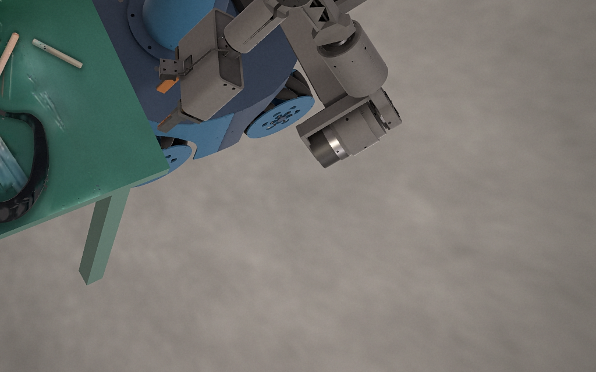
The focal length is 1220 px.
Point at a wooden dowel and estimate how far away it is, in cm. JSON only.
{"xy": [45, 46], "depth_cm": 219.5}
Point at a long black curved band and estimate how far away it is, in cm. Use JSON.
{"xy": [35, 189], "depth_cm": 207.0}
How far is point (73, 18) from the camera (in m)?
2.243
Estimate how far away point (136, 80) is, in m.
2.694
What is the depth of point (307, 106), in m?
2.952
